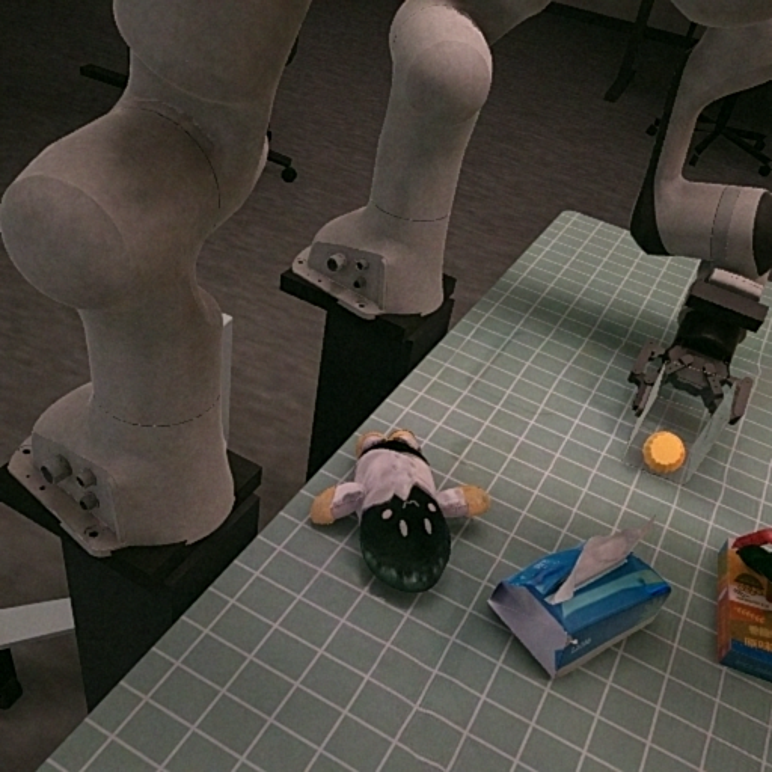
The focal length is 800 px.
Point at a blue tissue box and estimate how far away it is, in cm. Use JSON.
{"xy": [614, 617], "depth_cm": 71.3}
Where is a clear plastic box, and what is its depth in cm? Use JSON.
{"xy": [676, 442], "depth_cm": 92.1}
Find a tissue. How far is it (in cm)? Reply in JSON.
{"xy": [602, 548], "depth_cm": 71.2}
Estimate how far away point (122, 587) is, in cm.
78.4
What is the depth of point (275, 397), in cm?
207.4
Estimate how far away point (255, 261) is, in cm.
258.2
